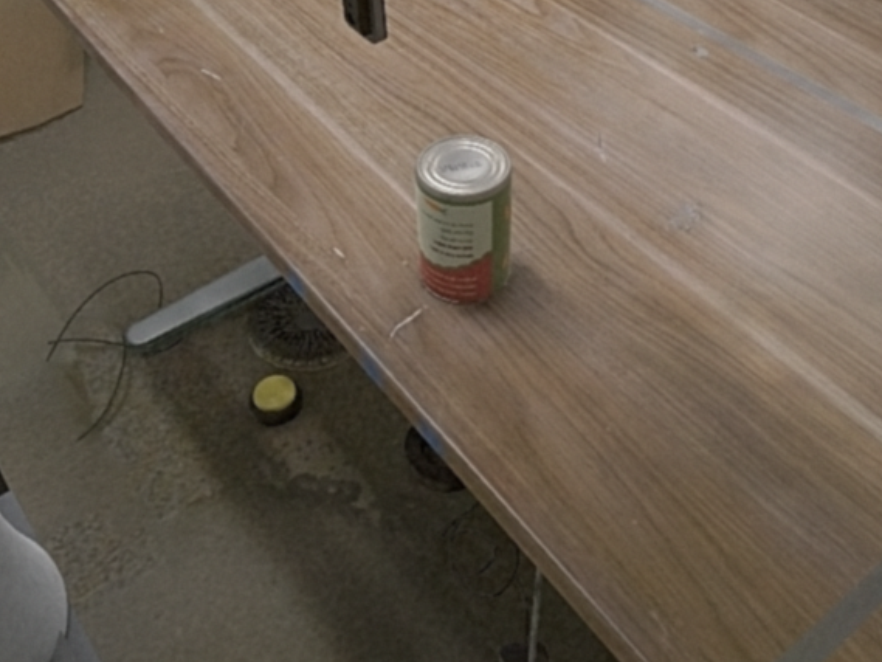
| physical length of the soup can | 11.9 cm. |
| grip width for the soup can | 6.4 cm. |
